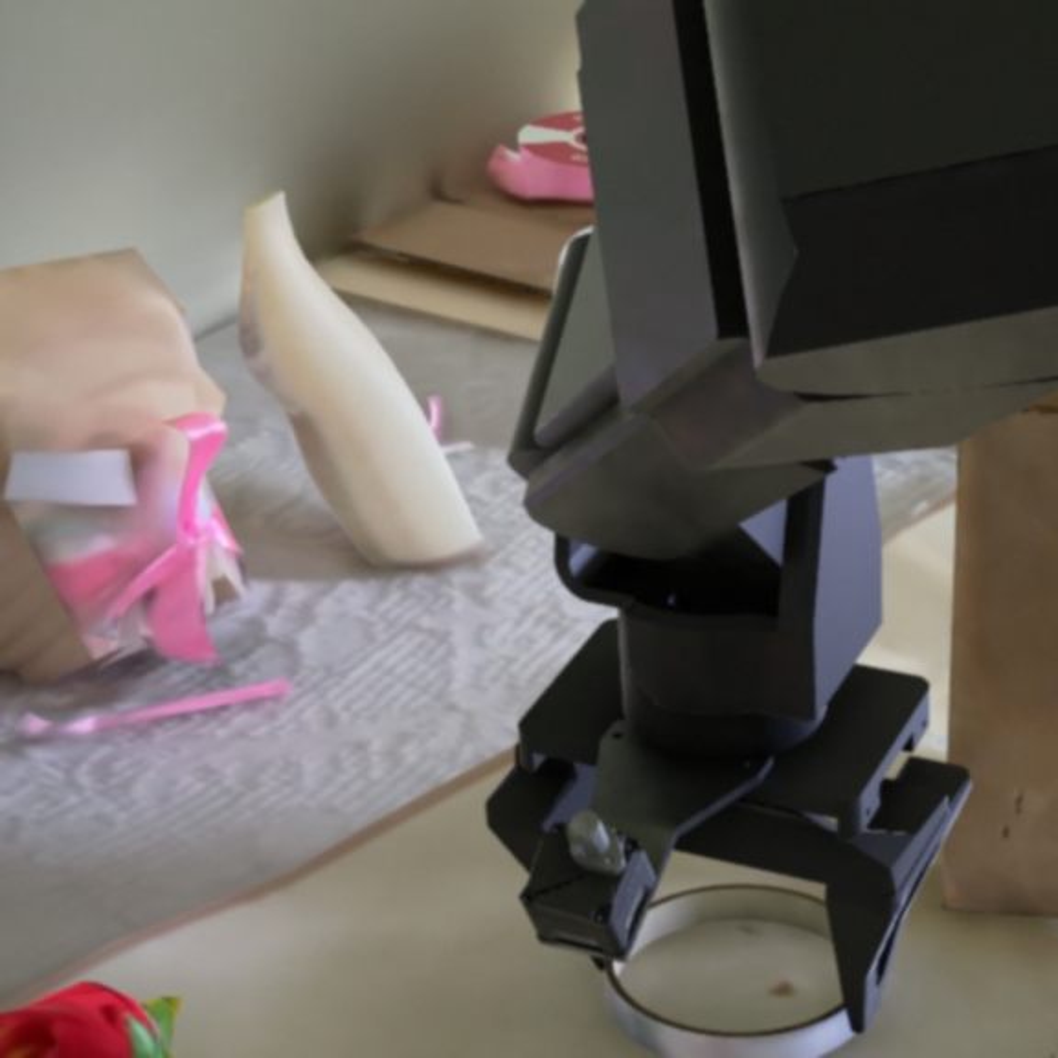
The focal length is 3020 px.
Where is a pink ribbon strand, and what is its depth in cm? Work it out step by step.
Pixel: (213, 698)
Edges: (14, 728), (287, 689)
Size in the image = √((287 − 14)² + (728 − 689)²) = 276 px
Physical size ≈ 9.5 cm
Depth = focal length × physical size ÷ size in the image = 3020 × 9.5 ÷ 276 = 103.9 cm
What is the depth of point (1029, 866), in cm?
92.7
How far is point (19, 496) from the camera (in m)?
1.018
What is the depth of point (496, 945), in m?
0.924
